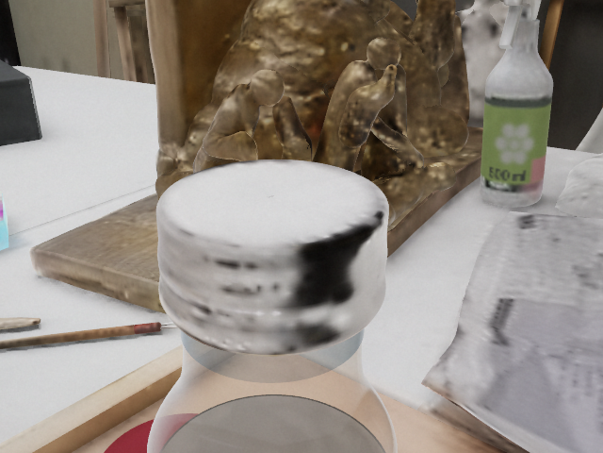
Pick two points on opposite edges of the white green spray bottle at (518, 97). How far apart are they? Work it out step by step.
Actual size ≈ 19.2 cm
Edge pixels: (511, 206), (523, 21)
Size in pixels = √((523 − 511)² + (206 − 21)²) = 185 px
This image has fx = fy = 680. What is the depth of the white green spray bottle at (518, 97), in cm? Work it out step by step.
Depth = focal length × actual size / size in pixels = 680 × 19.2 / 185 = 70.6 cm
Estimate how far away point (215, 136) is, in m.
0.560
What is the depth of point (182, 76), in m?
0.655
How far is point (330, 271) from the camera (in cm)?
10.5
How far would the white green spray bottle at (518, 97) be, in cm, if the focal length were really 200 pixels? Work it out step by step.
Depth = focal length × actual size / size in pixels = 200 × 19.2 / 185 = 20.8 cm
